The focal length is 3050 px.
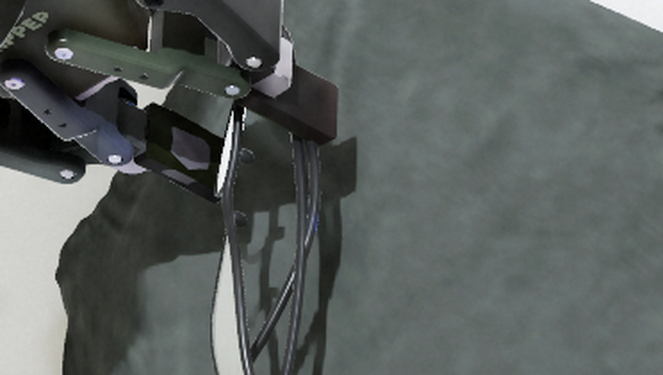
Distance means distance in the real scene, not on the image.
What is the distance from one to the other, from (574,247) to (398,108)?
0.12 metres

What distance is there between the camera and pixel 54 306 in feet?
3.94

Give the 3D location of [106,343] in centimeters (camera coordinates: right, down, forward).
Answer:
(-8.3, 5.7, 111.8)

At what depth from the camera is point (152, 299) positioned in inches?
43.44

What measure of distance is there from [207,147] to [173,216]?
87mm

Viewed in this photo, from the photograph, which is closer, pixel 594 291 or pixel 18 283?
pixel 594 291

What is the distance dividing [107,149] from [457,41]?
0.409ft

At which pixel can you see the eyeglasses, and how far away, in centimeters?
(232, 336), 97.5 centimeters

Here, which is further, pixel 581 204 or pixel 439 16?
pixel 439 16

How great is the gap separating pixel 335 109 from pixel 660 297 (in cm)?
15.1

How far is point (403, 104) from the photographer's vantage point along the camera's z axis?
3.408 ft

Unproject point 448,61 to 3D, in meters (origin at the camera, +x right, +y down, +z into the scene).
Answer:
(0.039, -0.042, 1.029)

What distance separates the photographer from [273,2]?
962 mm

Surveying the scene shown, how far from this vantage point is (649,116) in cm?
94.0

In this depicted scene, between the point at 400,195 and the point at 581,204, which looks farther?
the point at 400,195

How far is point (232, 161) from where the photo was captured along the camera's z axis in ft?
3.26

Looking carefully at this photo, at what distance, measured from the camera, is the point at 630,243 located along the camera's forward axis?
92.4 centimetres

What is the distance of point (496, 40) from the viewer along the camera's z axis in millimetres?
1016
